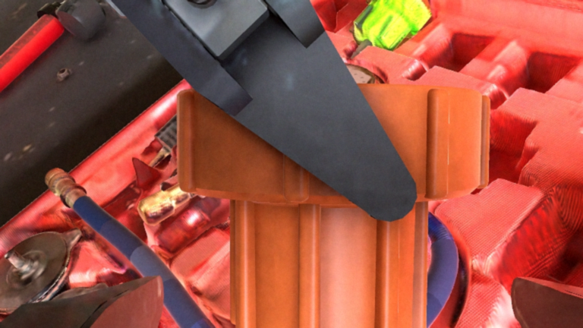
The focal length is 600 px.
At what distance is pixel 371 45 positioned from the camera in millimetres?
492

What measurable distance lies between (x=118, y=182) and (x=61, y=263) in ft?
0.298

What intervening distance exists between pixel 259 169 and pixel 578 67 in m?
0.368

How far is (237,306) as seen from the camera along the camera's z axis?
0.379 ft

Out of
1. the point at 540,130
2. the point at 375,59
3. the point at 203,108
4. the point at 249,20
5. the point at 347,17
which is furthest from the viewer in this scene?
the point at 347,17

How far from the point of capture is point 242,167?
0.099 meters

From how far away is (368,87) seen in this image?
9.4 centimetres

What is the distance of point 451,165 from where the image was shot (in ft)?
0.334

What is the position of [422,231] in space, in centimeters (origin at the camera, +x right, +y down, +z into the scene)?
(2.6, 1.3, 12.0)

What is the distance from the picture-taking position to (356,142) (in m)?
0.090

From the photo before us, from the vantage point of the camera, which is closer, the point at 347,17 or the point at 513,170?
the point at 513,170

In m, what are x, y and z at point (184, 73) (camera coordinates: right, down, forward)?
(-0.014, -0.012, 0.082)

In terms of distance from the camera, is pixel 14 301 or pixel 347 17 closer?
pixel 14 301

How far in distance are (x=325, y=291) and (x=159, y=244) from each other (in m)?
0.323

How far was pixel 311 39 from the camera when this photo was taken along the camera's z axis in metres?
0.086

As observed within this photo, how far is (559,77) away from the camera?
419mm

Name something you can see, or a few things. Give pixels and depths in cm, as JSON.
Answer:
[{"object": "red hand pump", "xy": [88, 23], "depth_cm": 73.8}]

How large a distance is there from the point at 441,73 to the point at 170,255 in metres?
0.229
